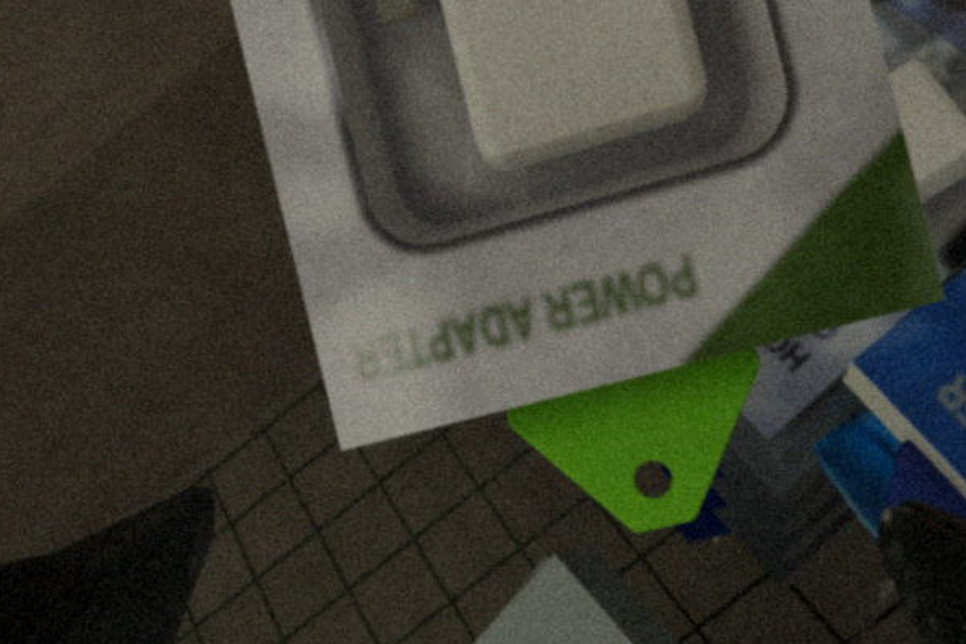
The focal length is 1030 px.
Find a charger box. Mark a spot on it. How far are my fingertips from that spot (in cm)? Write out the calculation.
Where the fingertips would meet: pixel (543, 497), depth ≈ 13.4 cm
Charger box: pixel (659, 160), depth ≈ 15.2 cm
Ahead = object depth − fingertip depth = 15.2 − 13.4 = 1.8 cm
Right of the fingertips ≈ 1.9 cm
Down from the fingertips ≈ -4.8 cm
Total distance = √(ahead² + right² + down²) = √(1.8² + 1.9² + (-4.8)²) = 5.5 cm
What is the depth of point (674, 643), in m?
0.340
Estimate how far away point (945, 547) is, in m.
0.110
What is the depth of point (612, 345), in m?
0.154
